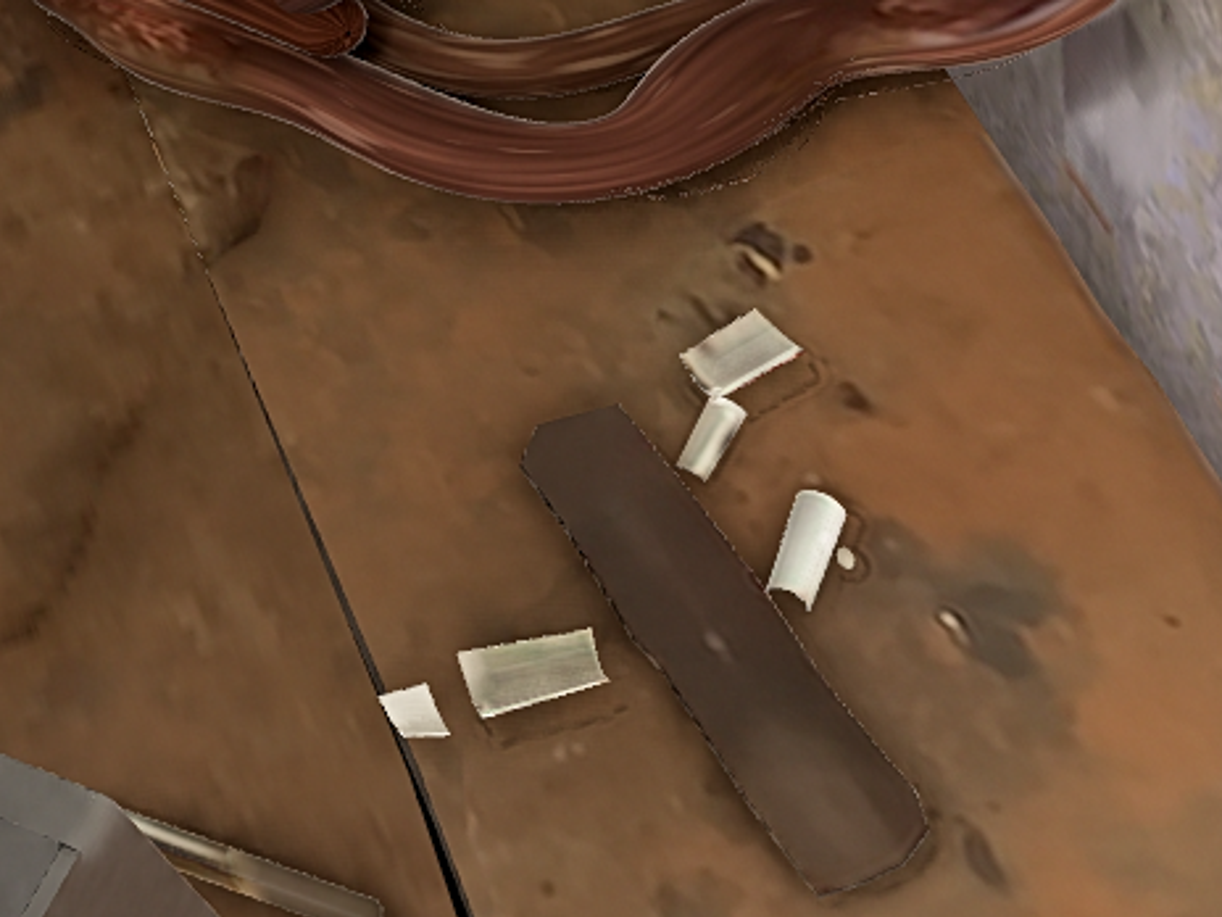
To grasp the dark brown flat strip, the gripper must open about 27 millimeters.
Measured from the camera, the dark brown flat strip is 408 millimeters away.
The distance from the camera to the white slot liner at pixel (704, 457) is 436 millimeters.
